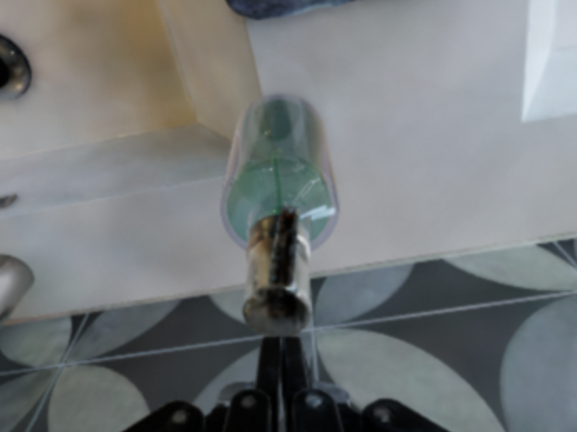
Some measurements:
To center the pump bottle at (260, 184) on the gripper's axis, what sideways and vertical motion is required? Left by 1.0 cm and up by 5.8 cm.
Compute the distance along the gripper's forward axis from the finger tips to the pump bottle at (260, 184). 7.1 cm.
